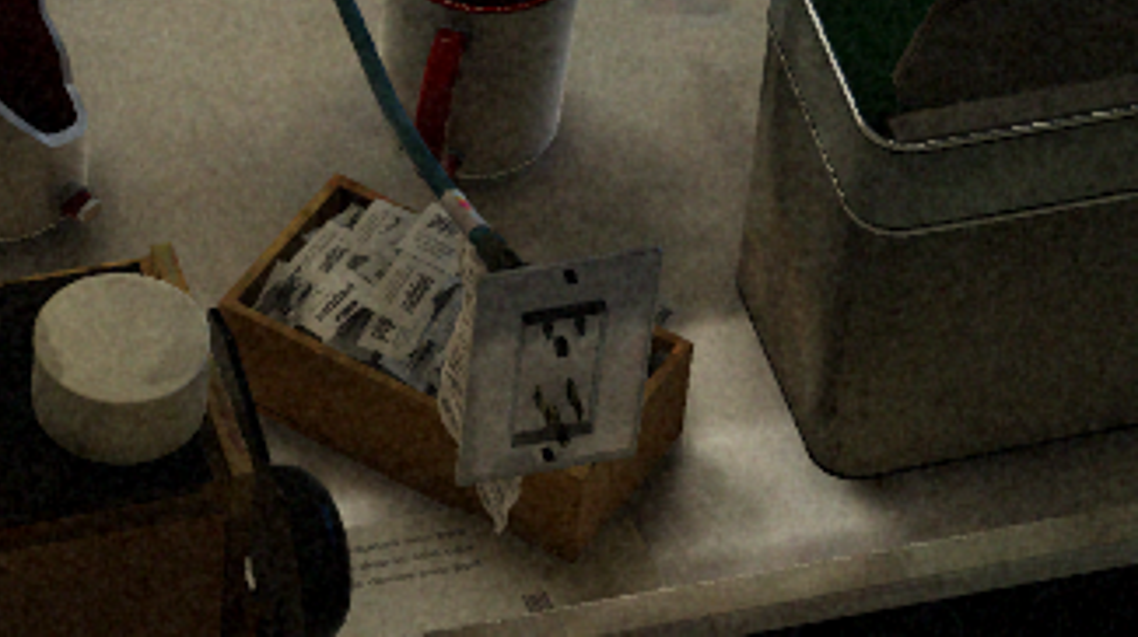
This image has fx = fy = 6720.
1. Would you mind estimating how wide the small round container at (89,383) is? Tell me briefly.
Looks like 0.06 m.
2. What is the distance between the camera and the wall outlet at (509,341)? Tell me briefly.
Somewhere near 2.44 m.
3. Tell me how far it is between the wall outlet at (509,341) and the white mug at (442,22). Tell me briefly.
Straight line: 0.37 m.
4. Tell me the distance from the camera to the broken white mug at (1,176). Tell me briefly.
The broken white mug at (1,176) sits about 2.80 m away.
